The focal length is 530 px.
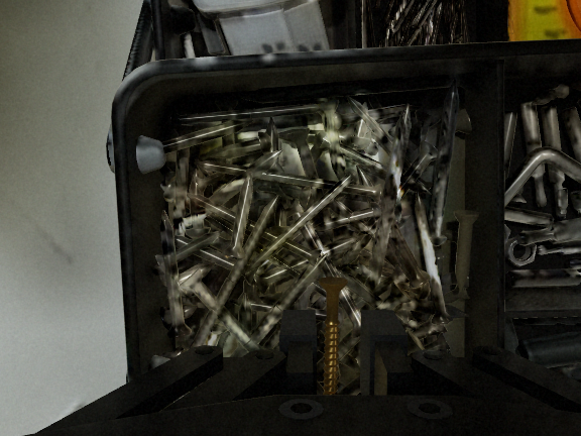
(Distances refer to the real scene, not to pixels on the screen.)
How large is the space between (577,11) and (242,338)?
0.416 ft

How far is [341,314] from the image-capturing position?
0.412 feet

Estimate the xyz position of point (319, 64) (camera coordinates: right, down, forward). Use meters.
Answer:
(0.006, -0.031, 0.106)

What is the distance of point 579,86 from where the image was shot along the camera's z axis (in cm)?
12.7

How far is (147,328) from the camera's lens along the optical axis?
119mm

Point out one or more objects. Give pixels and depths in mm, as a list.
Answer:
- brass screw (332, 337): 121 mm

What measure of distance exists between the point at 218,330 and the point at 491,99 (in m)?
0.079

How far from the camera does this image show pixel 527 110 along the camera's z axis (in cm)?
12.7

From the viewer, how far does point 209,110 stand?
0.429ft

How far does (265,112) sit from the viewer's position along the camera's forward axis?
122 millimetres

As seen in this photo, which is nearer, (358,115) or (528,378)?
(528,378)

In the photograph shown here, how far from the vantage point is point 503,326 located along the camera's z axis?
11.3cm

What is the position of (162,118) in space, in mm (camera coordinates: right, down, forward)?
(-31, -24, 132)

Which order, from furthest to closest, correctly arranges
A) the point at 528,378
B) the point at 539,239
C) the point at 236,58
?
the point at 539,239
the point at 236,58
the point at 528,378

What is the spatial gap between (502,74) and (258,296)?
0.240 ft

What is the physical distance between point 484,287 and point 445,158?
0.101 feet

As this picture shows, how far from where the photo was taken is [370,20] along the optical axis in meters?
0.165
